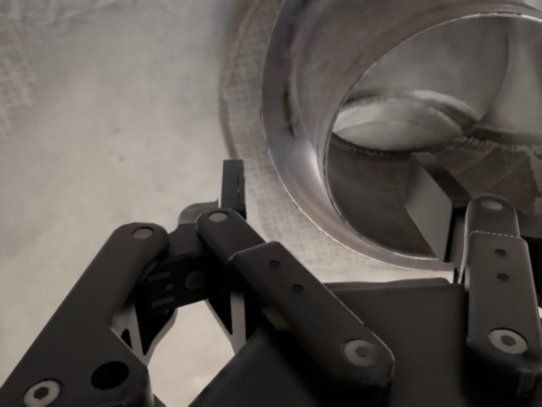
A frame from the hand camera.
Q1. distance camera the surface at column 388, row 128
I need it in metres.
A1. 0.310

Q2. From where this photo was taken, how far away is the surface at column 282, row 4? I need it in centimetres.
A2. 26.3

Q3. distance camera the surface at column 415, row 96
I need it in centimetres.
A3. 29.4

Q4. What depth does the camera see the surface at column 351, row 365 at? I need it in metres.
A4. 0.075

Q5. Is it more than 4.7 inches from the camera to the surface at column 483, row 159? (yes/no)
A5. Yes.

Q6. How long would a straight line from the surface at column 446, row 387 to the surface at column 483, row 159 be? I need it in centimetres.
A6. 23.7

